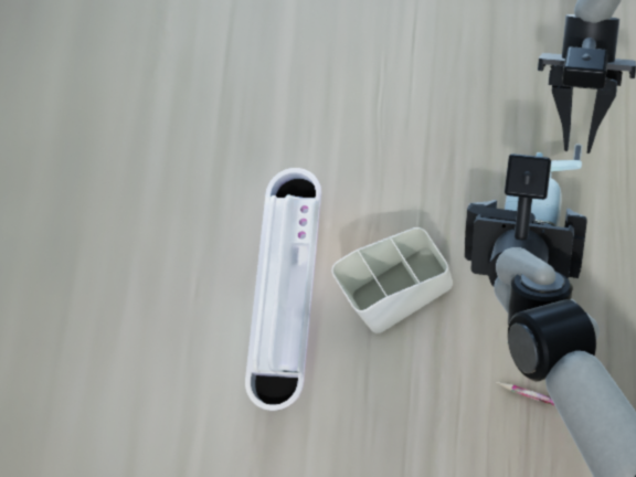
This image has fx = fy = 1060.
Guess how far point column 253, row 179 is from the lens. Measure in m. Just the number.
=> 1.33
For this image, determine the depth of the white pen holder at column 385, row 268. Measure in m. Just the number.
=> 1.25
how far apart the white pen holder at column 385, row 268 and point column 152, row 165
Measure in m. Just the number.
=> 0.34
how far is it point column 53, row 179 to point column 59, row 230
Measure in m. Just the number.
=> 0.07
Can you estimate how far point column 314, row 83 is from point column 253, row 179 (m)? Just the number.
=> 0.15
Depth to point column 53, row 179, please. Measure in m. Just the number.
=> 1.39
